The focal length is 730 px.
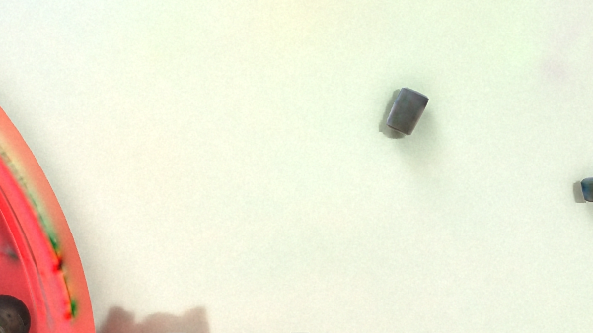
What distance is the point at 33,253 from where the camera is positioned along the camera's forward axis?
184mm

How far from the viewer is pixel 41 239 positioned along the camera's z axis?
183 millimetres

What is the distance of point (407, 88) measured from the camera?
20.8 centimetres

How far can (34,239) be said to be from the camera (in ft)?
0.60

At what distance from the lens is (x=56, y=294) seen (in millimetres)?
185

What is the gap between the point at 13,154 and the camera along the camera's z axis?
7.13 inches

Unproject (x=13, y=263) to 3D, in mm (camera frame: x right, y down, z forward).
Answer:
(-83, 29, 210)

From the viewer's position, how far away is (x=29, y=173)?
0.601 feet

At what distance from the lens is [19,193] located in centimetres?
18.0

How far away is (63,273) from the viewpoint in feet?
0.61
